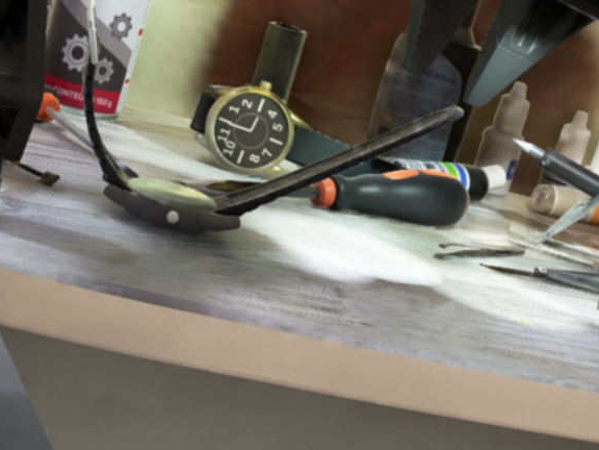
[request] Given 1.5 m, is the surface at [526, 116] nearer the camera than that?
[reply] Yes
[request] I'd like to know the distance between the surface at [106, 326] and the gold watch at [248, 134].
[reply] ~0.271 m
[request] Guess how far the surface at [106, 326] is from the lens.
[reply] ~0.594 m
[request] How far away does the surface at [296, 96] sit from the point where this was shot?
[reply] ~0.992 m
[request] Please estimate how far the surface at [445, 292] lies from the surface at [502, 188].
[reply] ~0.292 m
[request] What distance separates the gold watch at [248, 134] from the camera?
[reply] ~0.848 m
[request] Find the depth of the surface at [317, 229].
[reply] ~0.777 m
